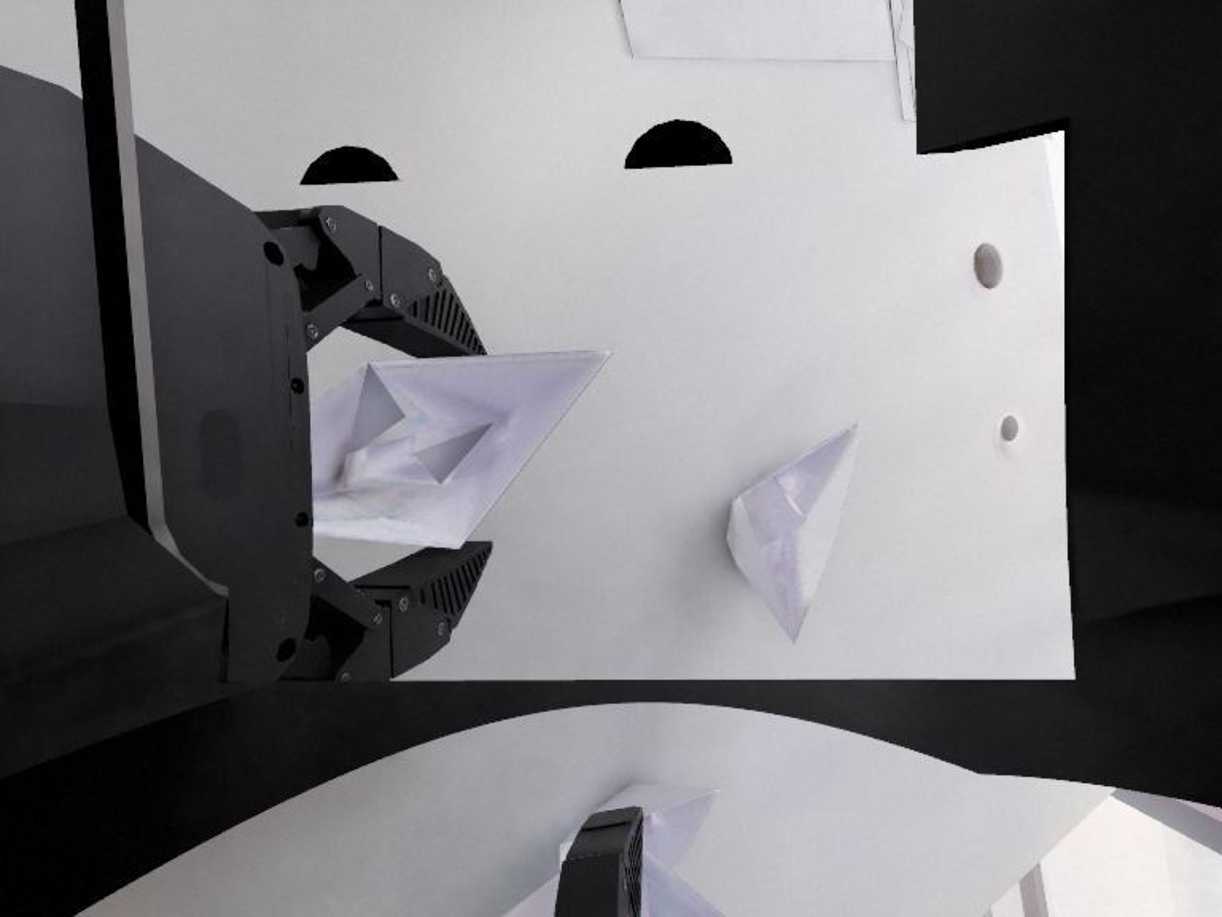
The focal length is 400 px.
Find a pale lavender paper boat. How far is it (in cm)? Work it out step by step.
Position in the image: (384, 464)
Opposite edges: (459, 356), (468, 537)
Apparent size = √((468 − 459)² + (537 − 356)²) = 181 px
Real size ≈ 8.0 cm
Depth = focal length × real size ÷ apparent size = 400 × 8.0 ÷ 181 = 17.7 cm
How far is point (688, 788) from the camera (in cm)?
27.9
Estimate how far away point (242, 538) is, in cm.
6.2
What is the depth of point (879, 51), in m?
0.394
